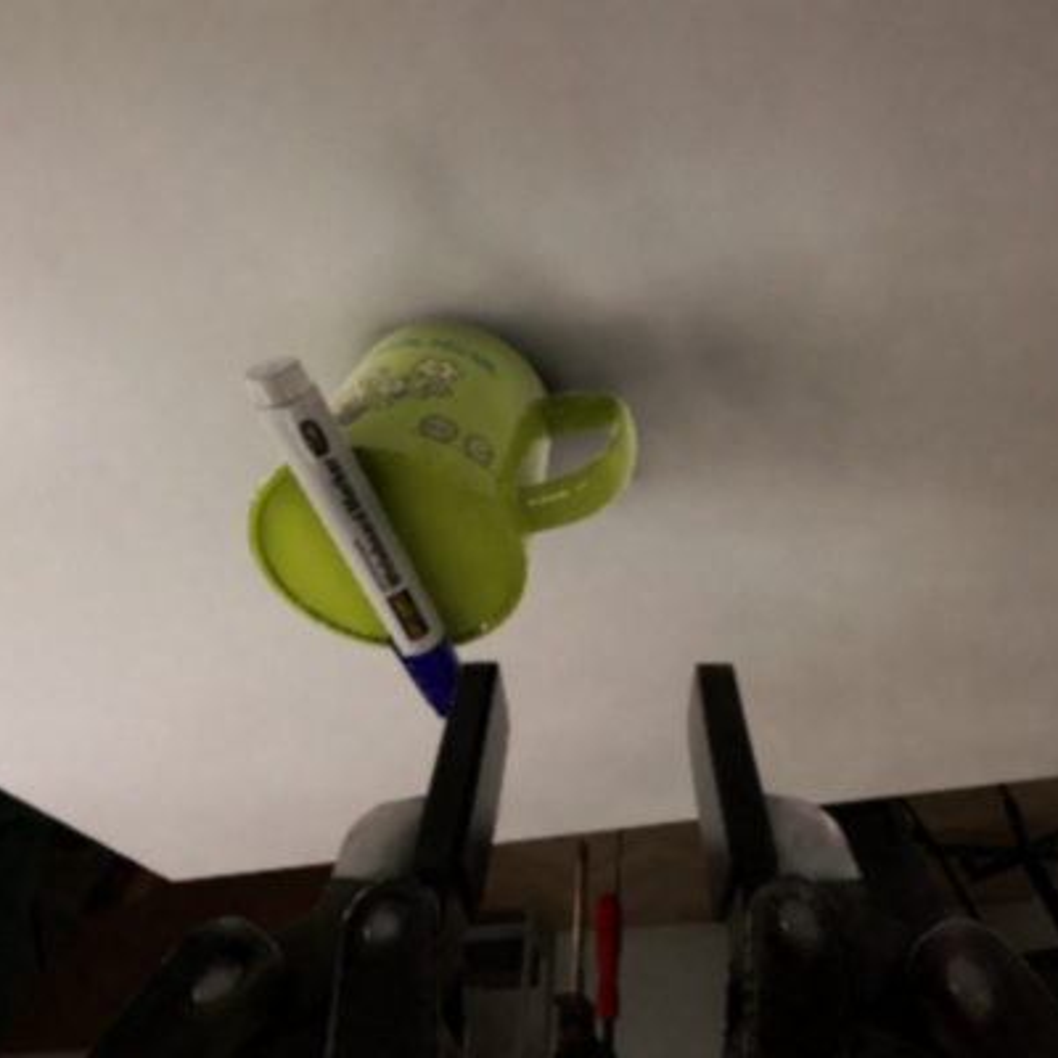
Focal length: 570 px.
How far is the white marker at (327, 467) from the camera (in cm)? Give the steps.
True span ~ 9.4 cm
Opposite edges: (265, 362), (434, 645)
Apparent span = sqrt((434 - 265)**2 + (645 - 362)**2) = 330 px
Distance = focal length * true span / apparent span = 570 * 9.4 / 330 = 16.2 cm
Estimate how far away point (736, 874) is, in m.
0.081
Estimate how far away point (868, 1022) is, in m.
0.068
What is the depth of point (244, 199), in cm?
20.0
